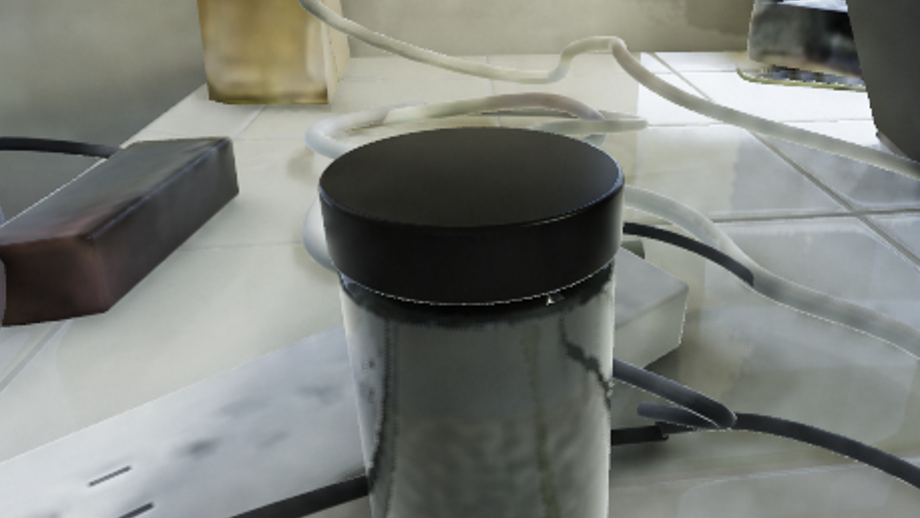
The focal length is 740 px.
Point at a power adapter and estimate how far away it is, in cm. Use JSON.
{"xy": [45, 276], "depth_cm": 23.5}
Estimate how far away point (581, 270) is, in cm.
9.8
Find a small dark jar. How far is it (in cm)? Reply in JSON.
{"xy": [473, 217], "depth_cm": 9.2}
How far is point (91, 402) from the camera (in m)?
0.203
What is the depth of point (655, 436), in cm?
18.6
